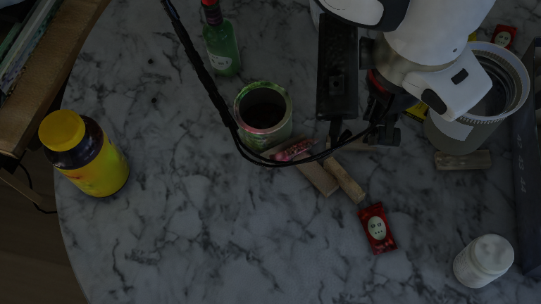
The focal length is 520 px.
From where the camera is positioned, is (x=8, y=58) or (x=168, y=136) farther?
(x=8, y=58)

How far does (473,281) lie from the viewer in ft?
2.175

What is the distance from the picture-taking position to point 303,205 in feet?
2.495

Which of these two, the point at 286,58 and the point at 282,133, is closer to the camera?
the point at 282,133

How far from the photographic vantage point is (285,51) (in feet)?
2.886

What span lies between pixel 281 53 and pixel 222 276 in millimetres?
383

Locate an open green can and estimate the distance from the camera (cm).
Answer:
(277, 134), 76.5 cm

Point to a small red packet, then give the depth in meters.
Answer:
[372,229], 0.730 meters

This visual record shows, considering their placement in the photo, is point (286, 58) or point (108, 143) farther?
point (286, 58)

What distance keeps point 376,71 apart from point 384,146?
0.371ft

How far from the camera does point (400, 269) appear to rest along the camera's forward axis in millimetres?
711

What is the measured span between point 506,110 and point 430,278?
24.2 centimetres

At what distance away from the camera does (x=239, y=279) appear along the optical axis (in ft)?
2.366

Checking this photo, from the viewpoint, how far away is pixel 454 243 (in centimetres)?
72.1

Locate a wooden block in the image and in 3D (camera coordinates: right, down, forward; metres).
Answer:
(446, 160), at (0.255, 0.012, 0.758)

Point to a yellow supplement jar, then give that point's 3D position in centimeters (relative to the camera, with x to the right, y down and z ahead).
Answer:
(96, 174), at (-23.9, 3.0, 71.4)

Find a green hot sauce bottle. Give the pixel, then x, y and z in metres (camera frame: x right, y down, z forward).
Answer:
(214, 33), at (-0.083, -0.176, 0.773)

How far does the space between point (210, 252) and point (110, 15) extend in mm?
484

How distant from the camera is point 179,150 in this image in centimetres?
81.3

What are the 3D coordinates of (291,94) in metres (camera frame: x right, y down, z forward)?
(0.034, -0.093, 0.842)

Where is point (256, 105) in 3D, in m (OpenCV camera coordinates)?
(-0.022, -0.074, 0.834)

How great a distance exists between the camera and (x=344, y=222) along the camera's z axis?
0.745m
